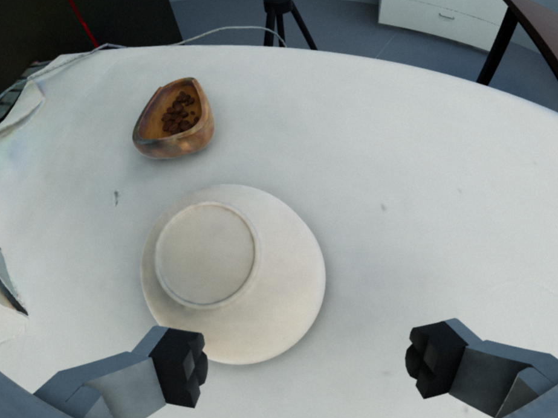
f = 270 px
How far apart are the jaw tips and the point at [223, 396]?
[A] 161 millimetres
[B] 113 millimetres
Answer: B
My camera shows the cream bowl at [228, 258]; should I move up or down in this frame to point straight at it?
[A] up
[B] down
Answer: A
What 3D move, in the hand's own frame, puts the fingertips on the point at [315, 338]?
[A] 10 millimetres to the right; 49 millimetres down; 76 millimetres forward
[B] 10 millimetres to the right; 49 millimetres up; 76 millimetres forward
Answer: A
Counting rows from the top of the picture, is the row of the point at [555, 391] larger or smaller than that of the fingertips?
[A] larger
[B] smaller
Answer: A
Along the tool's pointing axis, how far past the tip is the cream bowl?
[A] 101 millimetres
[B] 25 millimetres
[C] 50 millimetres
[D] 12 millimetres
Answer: C
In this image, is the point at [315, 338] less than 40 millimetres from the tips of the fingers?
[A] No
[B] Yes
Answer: A
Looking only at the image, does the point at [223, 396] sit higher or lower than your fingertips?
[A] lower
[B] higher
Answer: A
